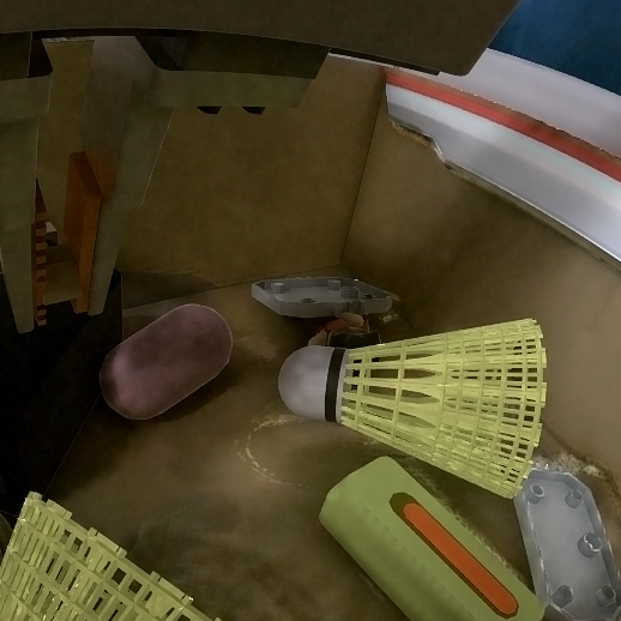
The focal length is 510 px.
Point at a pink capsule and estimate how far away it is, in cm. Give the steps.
Pixel: (205, 336)
Opposite edges: (143, 328), (188, 395)
Size in pixels = sqrt((188 - 143)**2 + (395 - 328)**2) = 81 px
Real size ~ 2.7 cm
Depth = focal length * real size / size in pixels = 510 * 2.7 / 81 = 17.0 cm
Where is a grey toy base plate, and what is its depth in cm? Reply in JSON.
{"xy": [547, 505], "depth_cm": 16.2}
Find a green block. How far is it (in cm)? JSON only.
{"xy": [379, 528], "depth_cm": 12.8}
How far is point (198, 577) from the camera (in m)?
0.127
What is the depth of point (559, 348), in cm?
17.3
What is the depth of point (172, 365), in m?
0.157
